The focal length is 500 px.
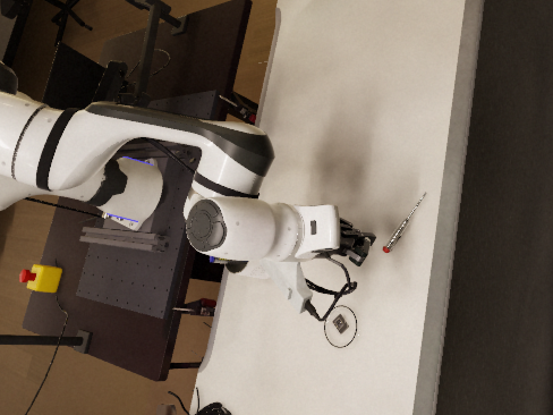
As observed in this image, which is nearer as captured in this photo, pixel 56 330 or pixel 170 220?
pixel 170 220

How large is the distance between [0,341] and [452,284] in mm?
1219

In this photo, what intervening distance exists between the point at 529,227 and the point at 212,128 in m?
0.451

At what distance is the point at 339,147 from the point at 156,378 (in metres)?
0.674

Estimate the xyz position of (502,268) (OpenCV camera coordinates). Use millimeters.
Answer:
(257, 70, 539)

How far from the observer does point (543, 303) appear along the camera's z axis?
655 millimetres

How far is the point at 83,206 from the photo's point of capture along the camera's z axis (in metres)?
1.691

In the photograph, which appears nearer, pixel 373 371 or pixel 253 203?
pixel 253 203

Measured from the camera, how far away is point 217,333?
1.240 meters

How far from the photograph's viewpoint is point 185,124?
72.6cm

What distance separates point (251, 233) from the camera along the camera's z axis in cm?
67.9

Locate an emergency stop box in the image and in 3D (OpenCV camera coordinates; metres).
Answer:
[39, 278], at (-0.678, 0.205, 1.629)

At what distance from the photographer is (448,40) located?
0.971 meters

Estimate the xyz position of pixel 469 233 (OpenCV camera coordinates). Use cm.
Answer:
(19.1, 2.6, 47.3)

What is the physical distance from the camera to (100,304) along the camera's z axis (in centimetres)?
148.2

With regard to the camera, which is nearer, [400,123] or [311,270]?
[400,123]

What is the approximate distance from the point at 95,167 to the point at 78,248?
977 mm

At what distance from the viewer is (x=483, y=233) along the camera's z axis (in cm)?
49.7
